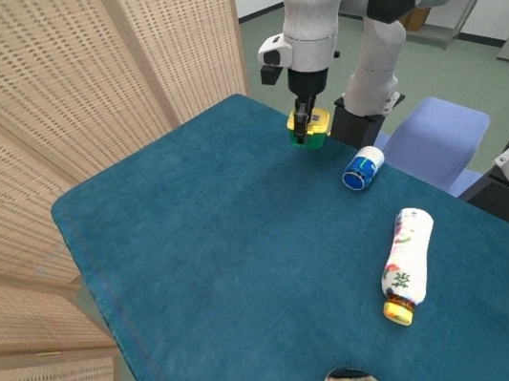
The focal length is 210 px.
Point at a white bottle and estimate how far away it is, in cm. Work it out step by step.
Pixel: (411, 243)
Edges: (401, 306), (412, 208)
Apparent size = sqrt((412 - 401)^2 + (306 - 208)^2) = 99 px
Physical size ≈ 19.2 cm
Depth = focal length * physical size / apparent size = 210 * 19.2 / 99 = 40.7 cm
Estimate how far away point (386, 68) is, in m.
0.60
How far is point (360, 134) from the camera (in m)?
0.75
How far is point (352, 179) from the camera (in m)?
0.52
